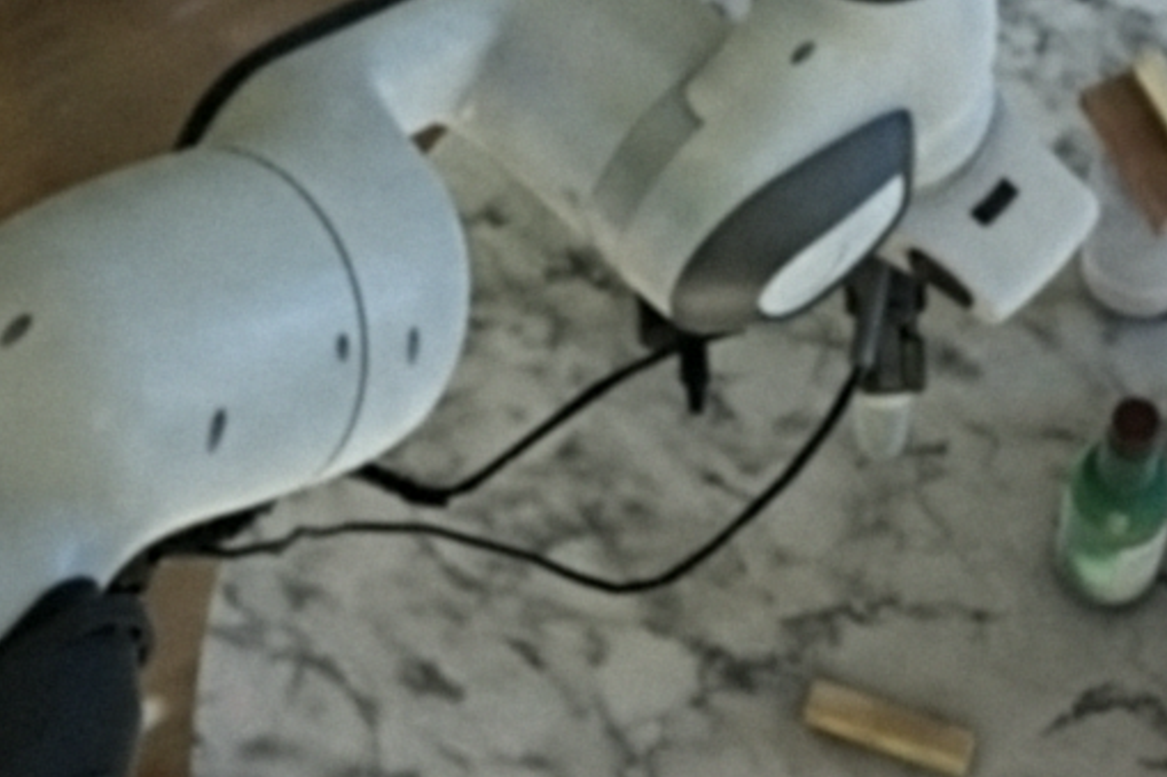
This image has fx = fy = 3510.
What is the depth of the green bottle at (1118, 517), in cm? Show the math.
Physical size: about 4.6 cm
Edges: (1064, 507), (1166, 526)
Size in the image = sqrt((1166 - 1064)^2 + (526 - 507)^2) = 104 px
Distance = focal length * physical size / size in the image = 3510 * 4.6 / 104 = 155.2 cm
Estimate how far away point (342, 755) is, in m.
1.627
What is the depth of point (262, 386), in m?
1.018
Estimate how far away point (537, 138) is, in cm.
127.4
